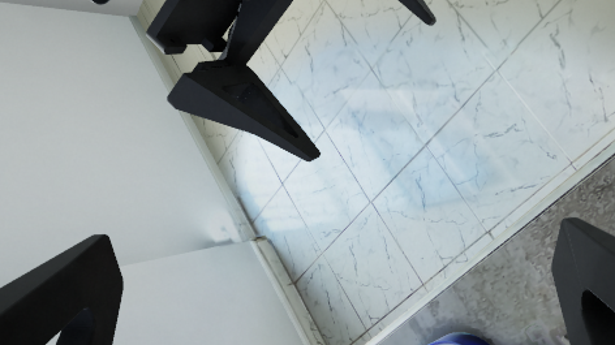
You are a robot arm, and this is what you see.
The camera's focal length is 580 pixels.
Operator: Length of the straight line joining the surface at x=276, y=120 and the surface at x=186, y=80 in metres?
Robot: 0.057
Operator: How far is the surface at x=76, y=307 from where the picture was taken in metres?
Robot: 0.103
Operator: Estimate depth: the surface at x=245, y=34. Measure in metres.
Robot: 0.328
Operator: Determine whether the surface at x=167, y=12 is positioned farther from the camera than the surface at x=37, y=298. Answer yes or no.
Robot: Yes.
